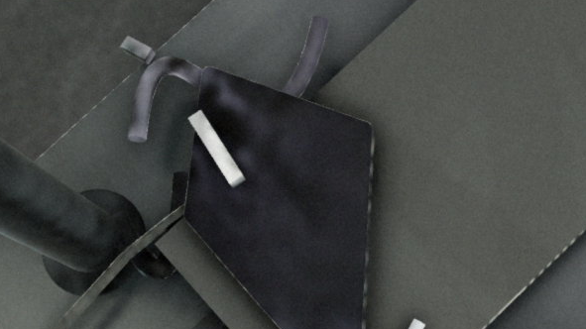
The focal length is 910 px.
the surface at (543, 213) depth value: 0.443 m
direct distance the black angular block at (266, 236)–the bent purple-grey tube at (153, 77): 0.110 m
the bent purple-grey tube at (153, 77) depth: 0.483 m
3D distance between the surface at (493, 307) and the surface at (543, 213): 0.052 m
